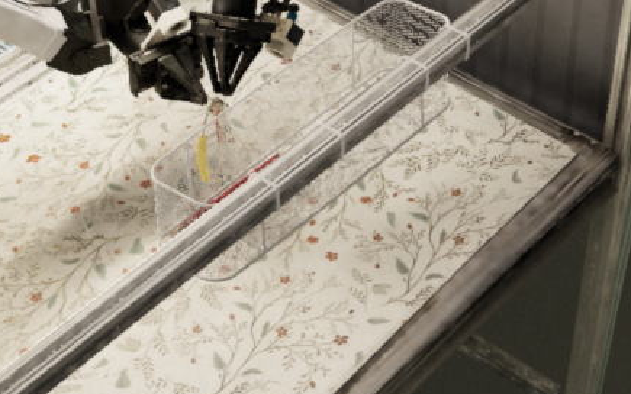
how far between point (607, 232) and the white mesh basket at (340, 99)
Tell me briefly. Estimated: 0.75 metres.
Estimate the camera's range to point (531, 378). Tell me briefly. Somewhere near 2.70 metres.
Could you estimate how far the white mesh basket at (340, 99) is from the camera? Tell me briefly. 1.77 metres from the camera.
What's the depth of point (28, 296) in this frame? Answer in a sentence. The camera is 2.03 metres from point (28, 296).
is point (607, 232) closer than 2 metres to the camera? no
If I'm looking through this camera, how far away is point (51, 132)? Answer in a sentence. It's 2.26 metres away.
